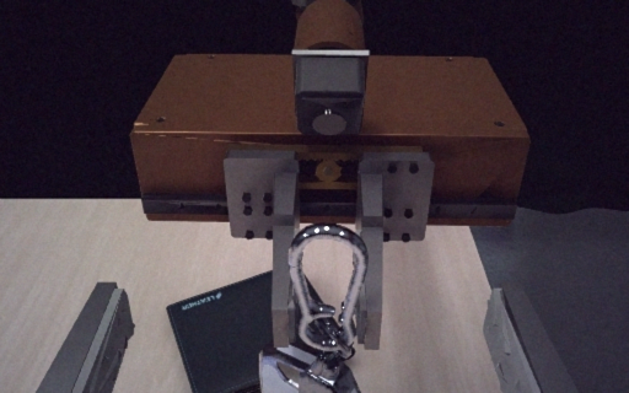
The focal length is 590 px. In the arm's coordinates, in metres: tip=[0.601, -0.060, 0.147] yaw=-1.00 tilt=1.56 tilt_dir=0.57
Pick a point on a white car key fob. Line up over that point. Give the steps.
White car key fob: pixel (315, 376)
Where the gripper would land: below the picture
Gap right in the picture ≈ 0.002 m
Gap up in the picture ≈ 0.022 m
Picture right, in the arm's axes = (cos(yaw), sin(yaw)) = (cos(-1.00), sin(-1.00)) = (0.540, -0.841)
Picture up, in the arm's axes = (-sin(yaw), cos(yaw)) = (0.841, 0.540)
Move = gap right · picture right + gap up · picture up = 0.002 · (0.540, -0.841) + 0.022 · (0.841, 0.540) = (0.020, 0.010) m
Target = tip + move = (0.601, -0.060) + (0.020, 0.010) = (0.621, -0.050) m
Distance to move = √(0.020² + 0.010²) = 0.022 m
Lined up before moving (within 0.02 m)? 0.022 ≥ 0.02, so no
